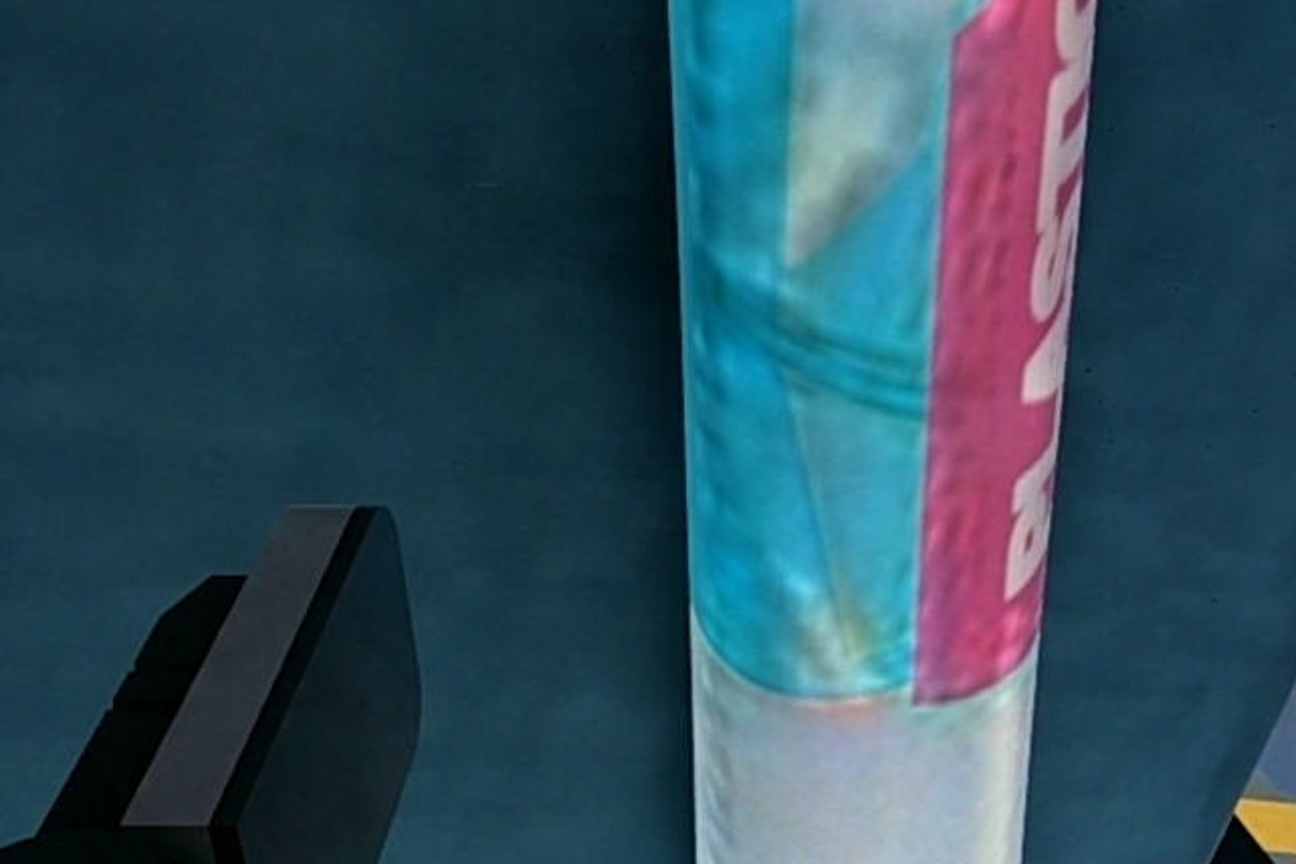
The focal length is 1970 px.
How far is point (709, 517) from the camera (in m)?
0.22
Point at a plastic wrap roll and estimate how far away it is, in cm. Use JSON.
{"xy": [915, 99], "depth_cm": 18.8}
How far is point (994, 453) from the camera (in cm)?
21.3
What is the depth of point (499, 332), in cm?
23.4
